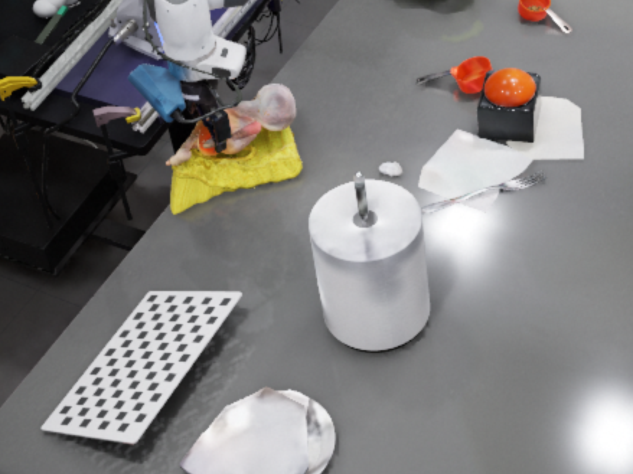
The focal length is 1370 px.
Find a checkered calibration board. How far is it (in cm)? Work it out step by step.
Position in the image: (118, 383)
Opposite edges: (86, 437), (202, 291)
Span in pixels = sqrt((202 - 86)^2 + (437 - 291)^2) = 186 px
Real span: about 30.5 cm
Distance from the camera = focal length * real span / span in pixels = 1370 * 30.5 / 186 = 224.7 cm
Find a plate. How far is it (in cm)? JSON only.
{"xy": [248, 463], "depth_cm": 196.3}
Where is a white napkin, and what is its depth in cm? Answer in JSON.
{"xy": [454, 175], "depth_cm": 240.0}
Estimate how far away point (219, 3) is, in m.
2.290
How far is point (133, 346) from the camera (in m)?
2.166
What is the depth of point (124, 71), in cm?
283.1
